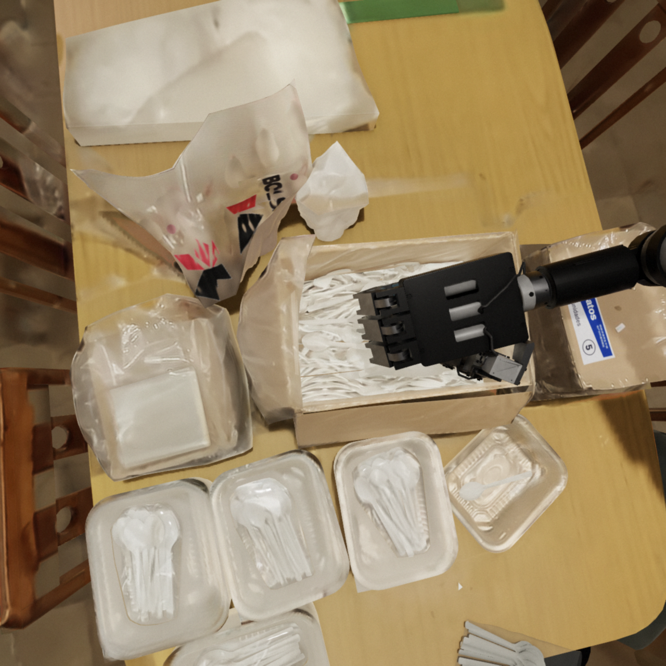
Tell me the distance from the camera to the spoons at <401, 525>.
=> That's 54.9 cm.
The large cardboard box at <278, 330> vs the clear container at <484, 459>, which is nearer the lens?
=> It looks like the large cardboard box is nearer.
Is it the case that point <205, 349> lies farther from the camera than point <481, 349>? Reply YES or NO.
=> YES
What distance is point <180, 482> from the camera at?
=> Around 51.6 cm.
depth of point <199, 111>
=> Its depth is about 63.7 cm.
Is point <439, 327> nearer to the point the photo was taken from than point <331, 283>? Reply YES or NO.
=> YES
what is distance of point <208, 563> to the camera
=> Approximately 54.0 cm.
